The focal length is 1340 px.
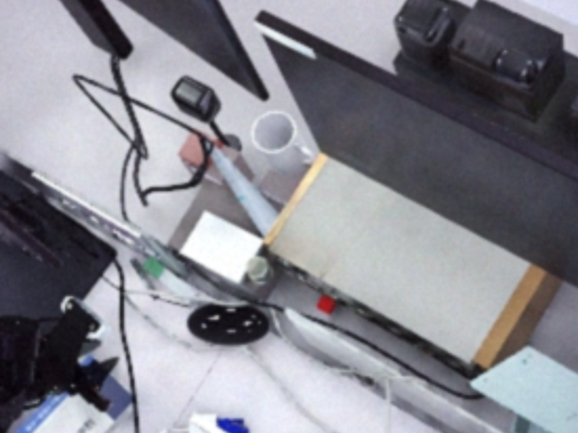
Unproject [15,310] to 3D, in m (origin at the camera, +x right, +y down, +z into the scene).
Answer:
(-0.395, 0.135, 1.937)

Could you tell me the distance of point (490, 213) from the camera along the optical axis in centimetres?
148.1

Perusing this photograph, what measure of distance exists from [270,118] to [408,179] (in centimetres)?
30.6

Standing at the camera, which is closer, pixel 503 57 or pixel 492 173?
pixel 492 173

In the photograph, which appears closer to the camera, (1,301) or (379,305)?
(379,305)

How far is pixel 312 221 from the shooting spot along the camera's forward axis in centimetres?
174.4

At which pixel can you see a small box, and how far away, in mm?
[202,244], 1841 mm

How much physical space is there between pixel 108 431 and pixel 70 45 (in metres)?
0.62

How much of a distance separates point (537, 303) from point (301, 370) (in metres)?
0.34

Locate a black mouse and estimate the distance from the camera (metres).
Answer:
(219, 333), 1.822 metres

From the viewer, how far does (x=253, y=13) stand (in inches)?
80.00

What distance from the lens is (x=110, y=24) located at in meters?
1.96

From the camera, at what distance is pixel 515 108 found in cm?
174.2

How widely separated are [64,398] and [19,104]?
48.5cm

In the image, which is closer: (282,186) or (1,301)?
(282,186)

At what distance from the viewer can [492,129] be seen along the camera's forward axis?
1265 mm

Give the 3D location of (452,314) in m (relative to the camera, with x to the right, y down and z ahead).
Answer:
(0.204, 0.121, 1.658)

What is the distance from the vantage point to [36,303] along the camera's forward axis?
76.11 inches

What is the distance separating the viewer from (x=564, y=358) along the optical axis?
1745 millimetres

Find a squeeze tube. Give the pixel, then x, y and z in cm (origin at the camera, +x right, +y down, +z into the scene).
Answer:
(257, 207), at (-4.3, -1.3, 181.5)
